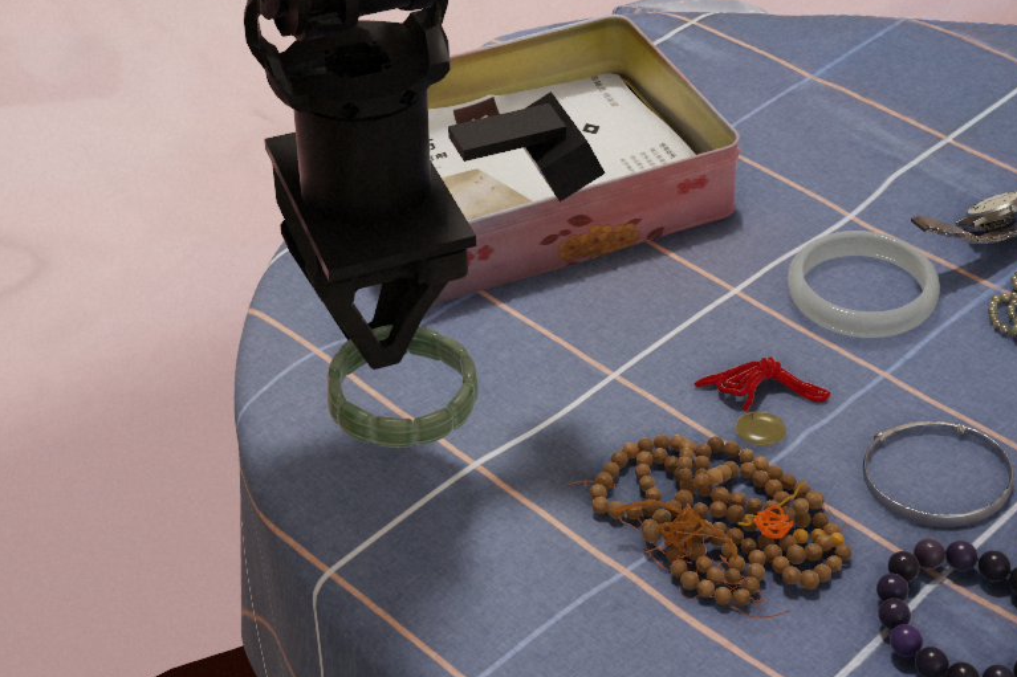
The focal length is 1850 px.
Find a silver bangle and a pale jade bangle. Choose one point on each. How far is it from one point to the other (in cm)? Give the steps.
Silver bangle: at (922, 516), depth ≈ 82.6 cm
Pale jade bangle: at (883, 326), depth ≈ 91.9 cm
Difference across the image ≈ 7.9 cm
Depth difference = 91.9 - 82.6 = 9.3 cm
Distance = sqrt(difference across the image^2 + depth difference^2) = sqrt(7.9^2 + 9.3^2) = 12.2 cm
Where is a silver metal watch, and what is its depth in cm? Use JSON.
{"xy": [989, 209], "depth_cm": 97.2}
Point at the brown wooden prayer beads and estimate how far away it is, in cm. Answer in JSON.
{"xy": [663, 527], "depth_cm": 81.2}
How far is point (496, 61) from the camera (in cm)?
108.6
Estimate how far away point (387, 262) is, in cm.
77.2
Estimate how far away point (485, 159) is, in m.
1.065
